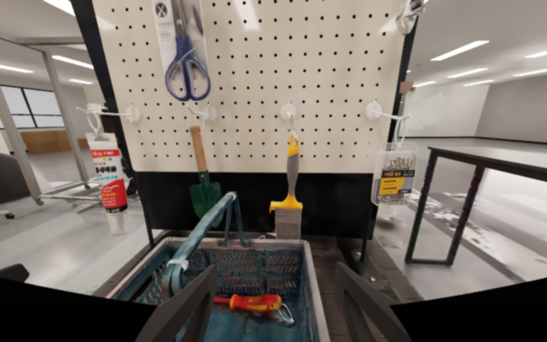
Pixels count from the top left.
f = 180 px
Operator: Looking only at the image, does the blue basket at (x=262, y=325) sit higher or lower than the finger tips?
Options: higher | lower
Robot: lower
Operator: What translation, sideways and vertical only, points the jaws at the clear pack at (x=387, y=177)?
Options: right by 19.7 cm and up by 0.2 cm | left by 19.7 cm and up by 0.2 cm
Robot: right by 19.7 cm and up by 0.2 cm
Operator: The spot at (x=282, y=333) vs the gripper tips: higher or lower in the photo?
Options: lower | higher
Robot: lower
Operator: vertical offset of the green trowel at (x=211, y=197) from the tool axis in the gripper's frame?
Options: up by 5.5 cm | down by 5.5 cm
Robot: down by 5.5 cm
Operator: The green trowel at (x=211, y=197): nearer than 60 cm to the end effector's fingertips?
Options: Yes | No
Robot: Yes
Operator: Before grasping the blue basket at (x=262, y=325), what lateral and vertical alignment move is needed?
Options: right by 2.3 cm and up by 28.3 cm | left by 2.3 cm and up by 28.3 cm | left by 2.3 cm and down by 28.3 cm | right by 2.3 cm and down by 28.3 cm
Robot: left by 2.3 cm and down by 28.3 cm
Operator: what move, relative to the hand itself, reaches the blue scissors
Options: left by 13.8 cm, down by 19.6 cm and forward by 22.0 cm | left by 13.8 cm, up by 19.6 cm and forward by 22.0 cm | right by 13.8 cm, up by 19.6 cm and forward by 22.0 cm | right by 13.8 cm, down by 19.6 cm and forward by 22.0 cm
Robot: left by 13.8 cm, up by 19.6 cm and forward by 22.0 cm
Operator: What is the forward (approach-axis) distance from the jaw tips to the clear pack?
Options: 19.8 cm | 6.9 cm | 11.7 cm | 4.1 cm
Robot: 19.8 cm
